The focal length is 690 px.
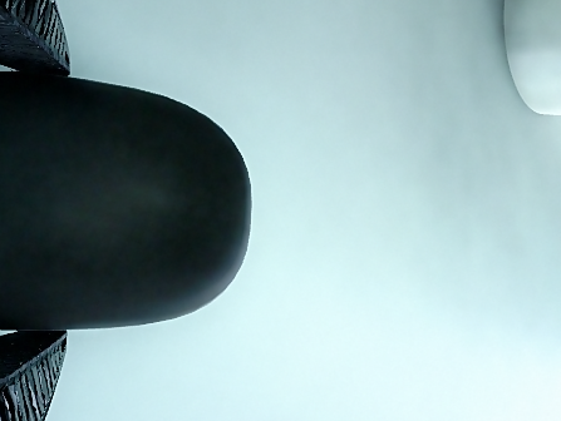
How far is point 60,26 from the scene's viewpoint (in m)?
0.18

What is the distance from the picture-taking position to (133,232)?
185 millimetres

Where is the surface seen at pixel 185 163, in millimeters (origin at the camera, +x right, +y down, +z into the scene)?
(-27, -13, 200)

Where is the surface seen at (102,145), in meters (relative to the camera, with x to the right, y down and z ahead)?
(-0.045, -0.016, 0.181)

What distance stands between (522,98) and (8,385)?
0.40m

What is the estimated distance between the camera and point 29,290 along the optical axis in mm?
167

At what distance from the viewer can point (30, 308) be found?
0.17 metres

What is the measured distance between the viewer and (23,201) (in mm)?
165

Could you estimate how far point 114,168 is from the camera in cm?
18.3

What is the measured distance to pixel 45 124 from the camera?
0.17 meters

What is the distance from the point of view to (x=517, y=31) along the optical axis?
431 millimetres

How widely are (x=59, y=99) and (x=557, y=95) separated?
0.35 m

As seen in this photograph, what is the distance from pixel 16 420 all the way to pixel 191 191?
3.03 inches

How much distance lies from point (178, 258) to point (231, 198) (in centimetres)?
2.8

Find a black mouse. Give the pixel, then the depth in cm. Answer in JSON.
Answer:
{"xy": [43, 154], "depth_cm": 16.9}

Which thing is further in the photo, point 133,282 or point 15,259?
point 133,282
